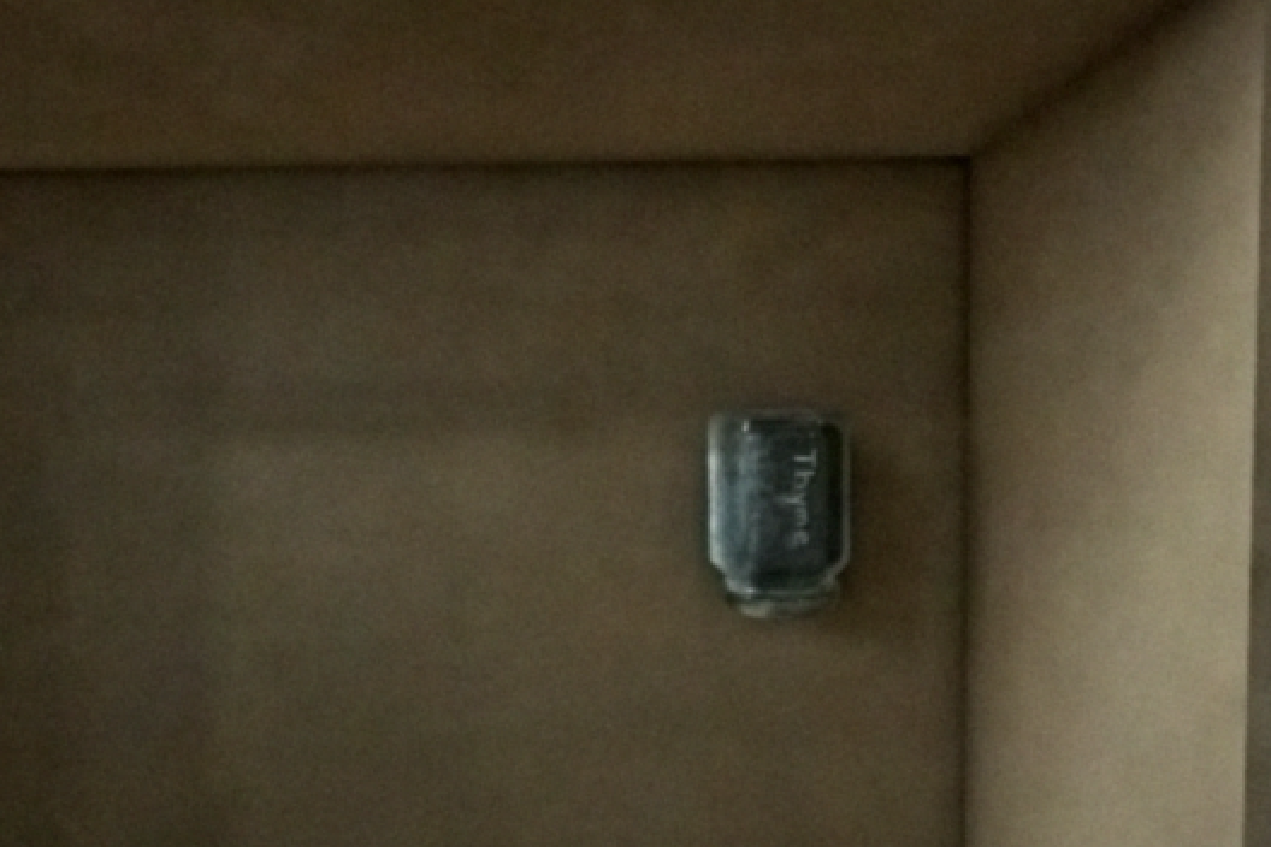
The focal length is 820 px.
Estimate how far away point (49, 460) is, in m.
0.418
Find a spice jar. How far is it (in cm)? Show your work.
Location: (802, 463)
Edges: (778, 409), (778, 599)
Apparent size = 599 - 409 = 190 px
Real size ≈ 8.5 cm
Distance from the camera = focal length × real size / apparent size = 820 × 8.5 / 190 = 36.7 cm
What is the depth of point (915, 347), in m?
0.409
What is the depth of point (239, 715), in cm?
42.4
